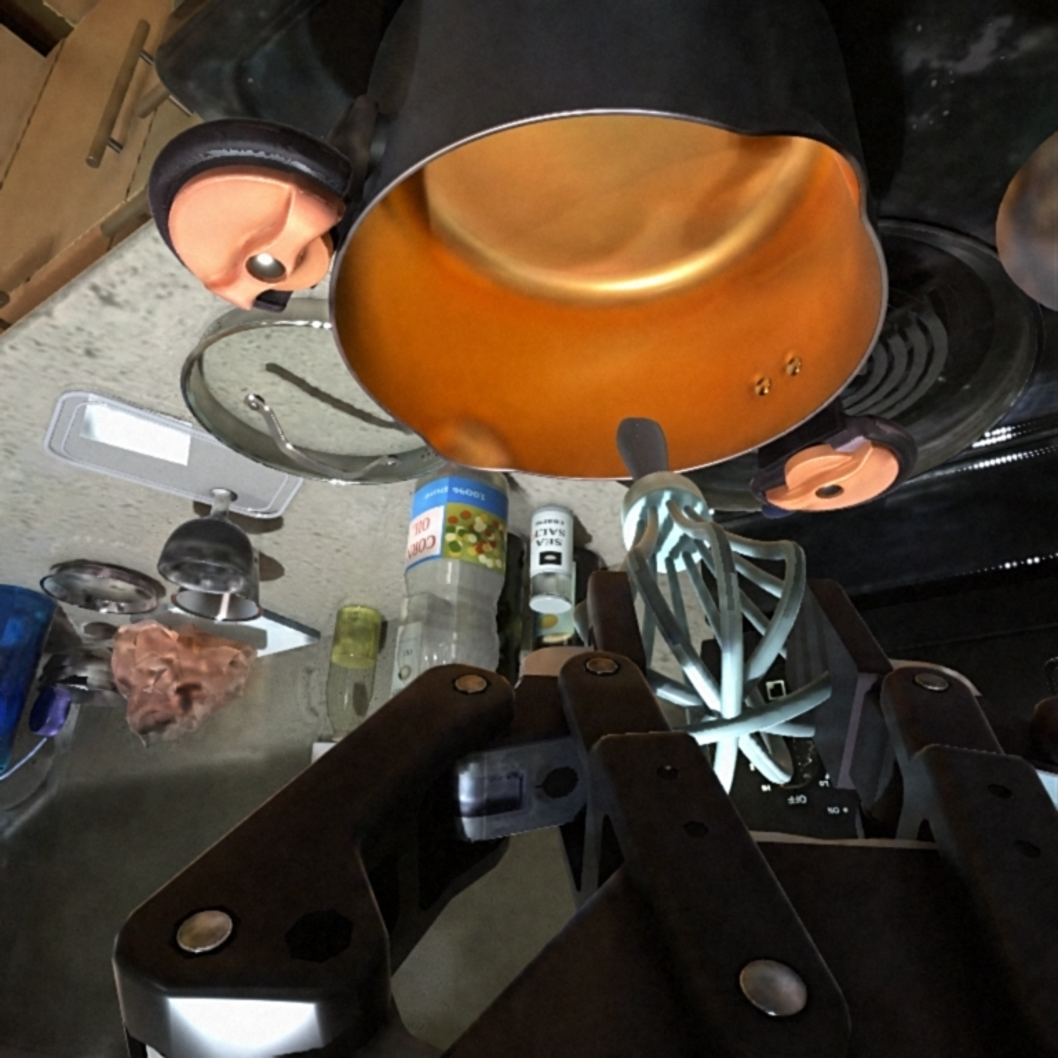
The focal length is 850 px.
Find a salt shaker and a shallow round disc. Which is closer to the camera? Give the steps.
Salt shaker: pixel (547, 577), depth ≈ 83.6 cm
Shallow round disc: pixel (109, 598), depth ≈ 114.5 cm
Comparison: 83.6 < 114.5
Closer to the camera: salt shaker
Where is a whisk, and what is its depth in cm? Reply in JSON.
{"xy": [652, 515], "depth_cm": 21.7}
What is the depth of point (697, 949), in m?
0.069
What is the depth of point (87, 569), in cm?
103.6
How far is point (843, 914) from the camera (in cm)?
8.2
